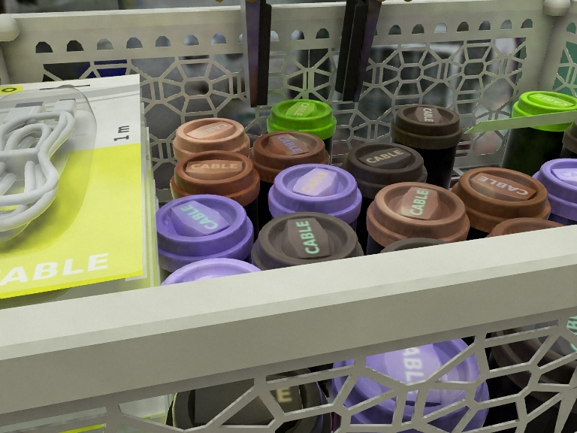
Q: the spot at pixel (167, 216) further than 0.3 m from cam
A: nope
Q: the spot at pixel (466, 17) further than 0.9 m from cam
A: nope
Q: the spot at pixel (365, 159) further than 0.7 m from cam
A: nope
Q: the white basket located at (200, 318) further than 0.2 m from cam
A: nope
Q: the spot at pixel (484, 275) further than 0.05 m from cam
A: yep
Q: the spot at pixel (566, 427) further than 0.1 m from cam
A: yep
